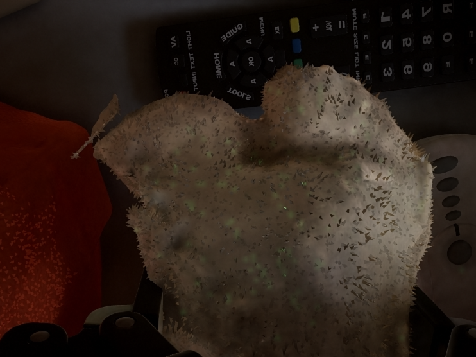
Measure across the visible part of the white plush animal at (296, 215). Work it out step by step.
Physical size ≈ 9.2 cm
Edges: (127, 215), (433, 215)
Size in pixels = 433 - 127 = 306 px
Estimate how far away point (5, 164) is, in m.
0.181
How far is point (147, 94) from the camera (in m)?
0.277
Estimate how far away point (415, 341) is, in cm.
13.5
